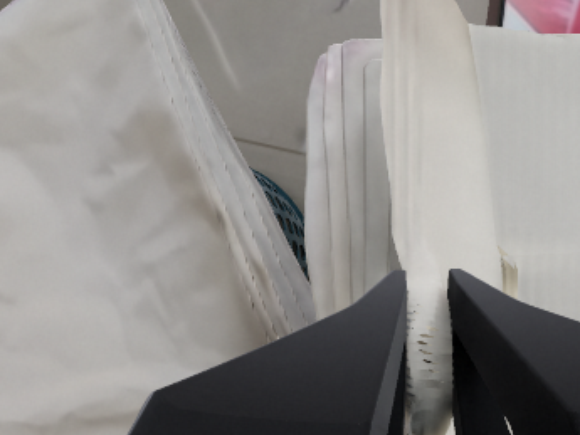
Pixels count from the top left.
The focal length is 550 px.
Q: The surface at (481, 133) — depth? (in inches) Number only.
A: 8.3
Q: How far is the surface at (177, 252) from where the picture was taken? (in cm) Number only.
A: 37.6
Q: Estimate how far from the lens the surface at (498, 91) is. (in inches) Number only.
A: 8.7
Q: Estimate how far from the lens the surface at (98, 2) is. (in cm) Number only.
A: 39.3
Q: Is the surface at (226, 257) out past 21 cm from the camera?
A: yes
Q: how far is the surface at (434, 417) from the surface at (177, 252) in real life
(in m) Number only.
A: 0.296
